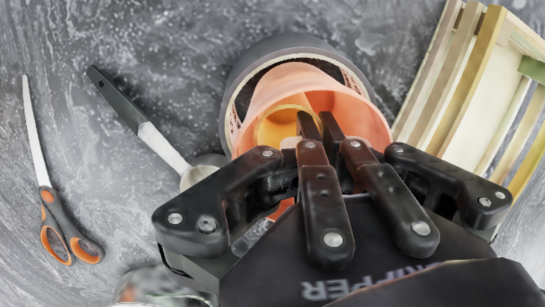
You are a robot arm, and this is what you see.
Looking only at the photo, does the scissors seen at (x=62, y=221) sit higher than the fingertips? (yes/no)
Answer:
No
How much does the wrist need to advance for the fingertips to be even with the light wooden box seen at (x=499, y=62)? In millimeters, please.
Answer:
40 millimetres
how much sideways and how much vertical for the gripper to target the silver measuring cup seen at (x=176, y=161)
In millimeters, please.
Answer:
86 millimetres to the left; 36 millimetres down
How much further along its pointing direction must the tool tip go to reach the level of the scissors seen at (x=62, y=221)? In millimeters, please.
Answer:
34 millimetres
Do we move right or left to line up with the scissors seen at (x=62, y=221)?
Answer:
Left
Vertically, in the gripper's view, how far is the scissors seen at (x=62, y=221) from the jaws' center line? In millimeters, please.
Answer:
117 millimetres down
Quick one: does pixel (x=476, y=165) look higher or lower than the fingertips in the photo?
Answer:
Lower
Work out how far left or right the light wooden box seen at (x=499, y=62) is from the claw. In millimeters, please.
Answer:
166 millimetres to the right
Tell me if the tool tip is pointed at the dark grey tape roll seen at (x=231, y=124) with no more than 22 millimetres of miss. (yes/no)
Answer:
No
